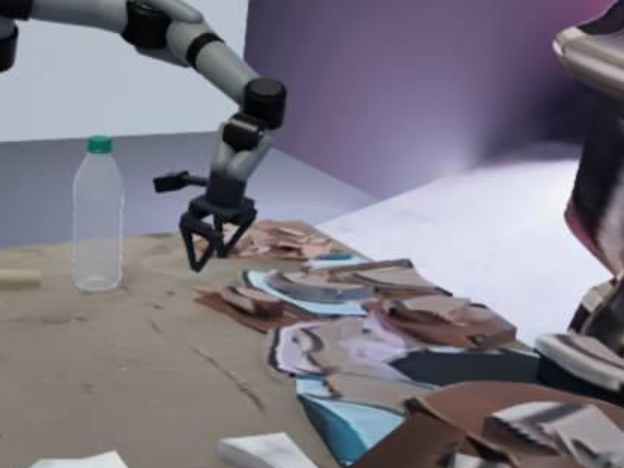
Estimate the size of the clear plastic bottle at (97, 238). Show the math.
Physical size ≈ 20.6 cm
Opposite edges: (96, 290), (100, 153)
Size in pixels = √((100 − 96)² + (290 − 153)²) = 137 px
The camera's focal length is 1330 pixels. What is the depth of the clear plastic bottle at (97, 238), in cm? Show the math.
Depth = focal length × physical size ÷ size in pixels = 1330 × 20.6 ÷ 137 = 200.0 cm
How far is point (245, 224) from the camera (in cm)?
200.6
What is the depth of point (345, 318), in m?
1.901
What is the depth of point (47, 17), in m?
2.111
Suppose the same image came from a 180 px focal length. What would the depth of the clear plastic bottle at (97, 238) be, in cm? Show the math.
Depth = focal length × physical size ÷ size in pixels = 180 × 20.6 ÷ 137 = 27.1 cm
